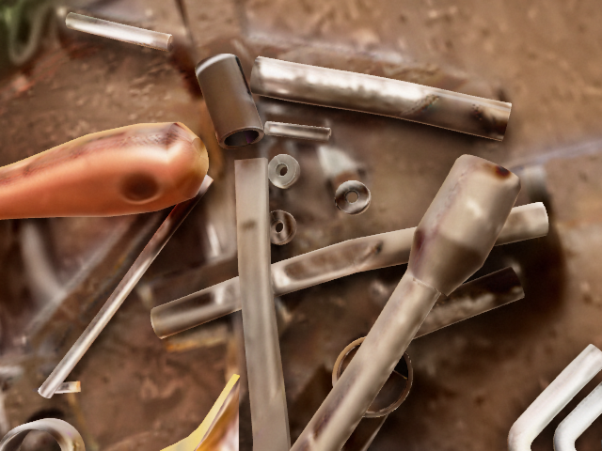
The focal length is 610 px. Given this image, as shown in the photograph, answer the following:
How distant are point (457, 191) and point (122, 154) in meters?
0.105

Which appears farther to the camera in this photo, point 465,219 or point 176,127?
point 176,127

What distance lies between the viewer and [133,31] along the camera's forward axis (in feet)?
0.764

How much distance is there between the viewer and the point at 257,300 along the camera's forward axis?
20.5 cm

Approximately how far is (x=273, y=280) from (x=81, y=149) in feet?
0.252

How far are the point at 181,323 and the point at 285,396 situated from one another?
0.044 m

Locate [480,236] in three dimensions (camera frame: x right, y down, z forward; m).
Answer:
(0.052, 0.003, 0.179)

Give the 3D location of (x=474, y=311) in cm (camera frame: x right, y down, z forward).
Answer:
(5.7, 2.8, 20.1)

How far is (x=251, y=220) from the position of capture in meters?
0.208

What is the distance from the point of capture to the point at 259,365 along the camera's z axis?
203mm

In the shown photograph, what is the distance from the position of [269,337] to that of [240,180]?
2.14 inches

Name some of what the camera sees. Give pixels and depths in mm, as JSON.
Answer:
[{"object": "orange screwdriver", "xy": [166, 154], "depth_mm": 195}]

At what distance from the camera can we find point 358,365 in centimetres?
18.4

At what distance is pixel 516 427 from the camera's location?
0.632 feet

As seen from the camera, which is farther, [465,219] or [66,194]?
[66,194]

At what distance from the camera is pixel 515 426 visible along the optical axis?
19.3 cm

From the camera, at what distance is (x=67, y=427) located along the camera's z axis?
0.710ft
